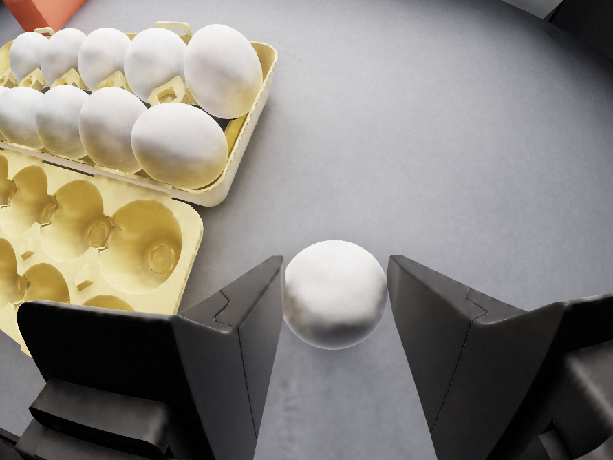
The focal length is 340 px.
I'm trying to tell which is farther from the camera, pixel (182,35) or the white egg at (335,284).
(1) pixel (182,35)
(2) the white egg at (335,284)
1
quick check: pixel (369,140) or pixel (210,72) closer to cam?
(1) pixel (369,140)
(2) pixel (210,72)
2
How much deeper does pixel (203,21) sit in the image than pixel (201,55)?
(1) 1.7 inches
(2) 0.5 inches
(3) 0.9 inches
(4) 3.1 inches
4
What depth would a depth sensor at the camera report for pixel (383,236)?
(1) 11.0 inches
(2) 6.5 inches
2
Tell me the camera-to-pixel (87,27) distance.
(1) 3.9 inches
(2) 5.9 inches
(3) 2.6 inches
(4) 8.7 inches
4
